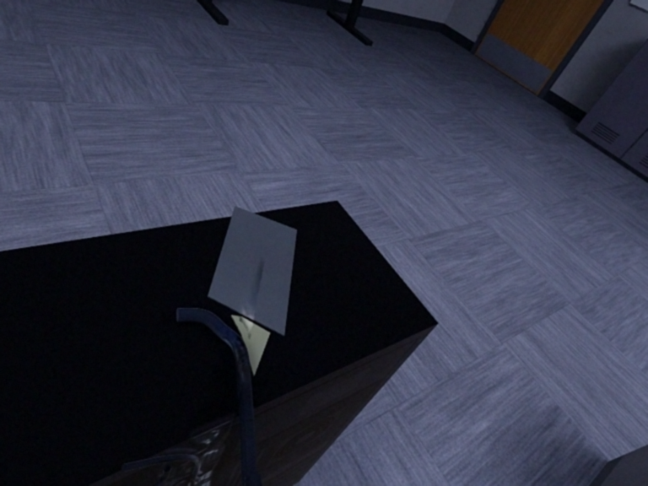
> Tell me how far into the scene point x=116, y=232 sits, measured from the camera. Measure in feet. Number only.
3.7
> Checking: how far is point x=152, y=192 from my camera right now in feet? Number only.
4.3
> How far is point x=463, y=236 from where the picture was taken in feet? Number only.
5.6
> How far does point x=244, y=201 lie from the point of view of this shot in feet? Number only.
4.6
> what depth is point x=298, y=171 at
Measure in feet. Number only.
5.4
